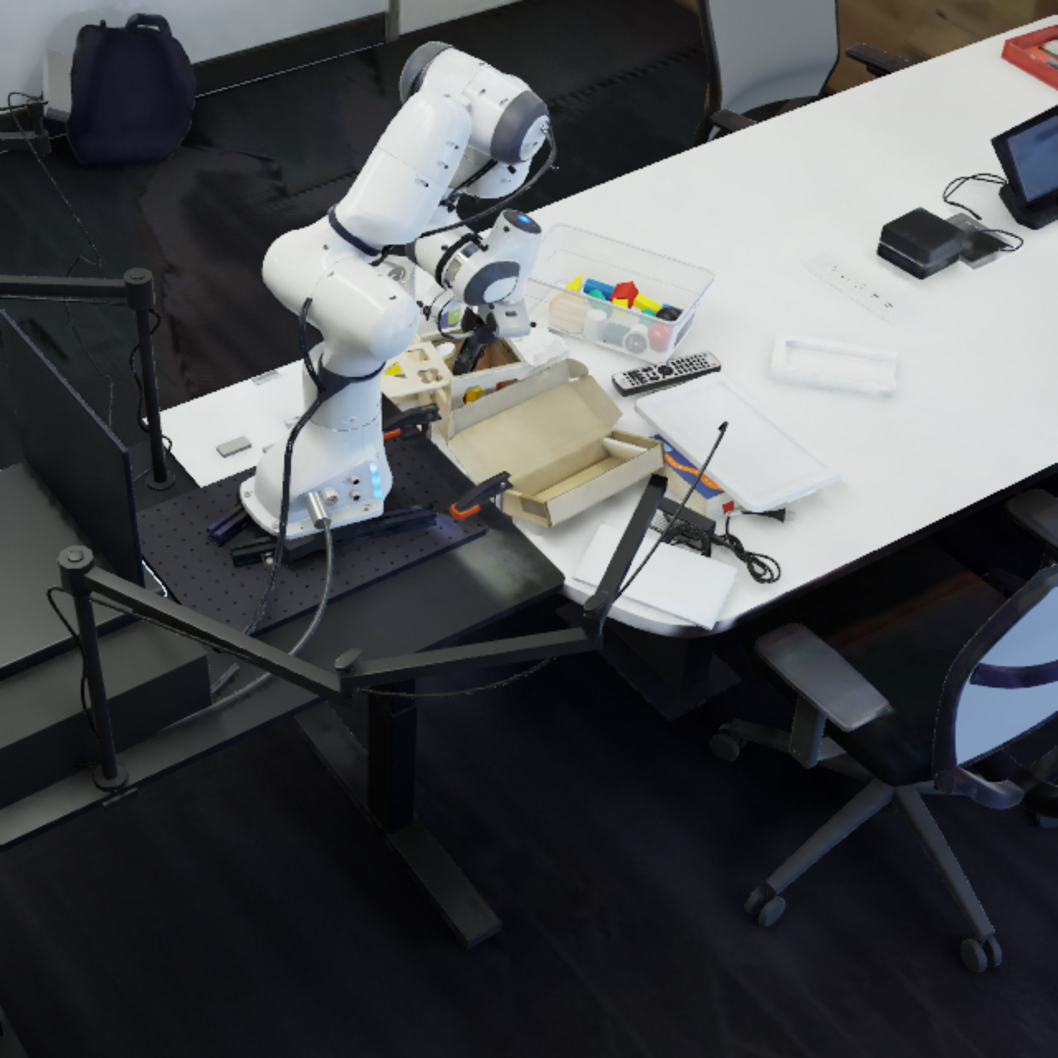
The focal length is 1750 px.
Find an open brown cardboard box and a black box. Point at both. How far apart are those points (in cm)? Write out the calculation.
Open brown cardboard box: at (561, 424), depth ≈ 294.6 cm
Black box: at (919, 245), depth ≈ 340.1 cm
Offset across the image ≈ 80.0 cm
Depth offset = 340.1 - 294.6 = 45.5 cm
Distance = √(offset across the image² + depth offset²) = √(80.0² + 45.5²) = 92.0 cm
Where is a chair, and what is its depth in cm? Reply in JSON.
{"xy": [966, 668], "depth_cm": 265.2}
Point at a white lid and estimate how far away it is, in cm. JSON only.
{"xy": [686, 410], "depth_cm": 300.1}
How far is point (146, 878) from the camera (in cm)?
318.3
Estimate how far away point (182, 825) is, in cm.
327.6
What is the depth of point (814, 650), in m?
2.853
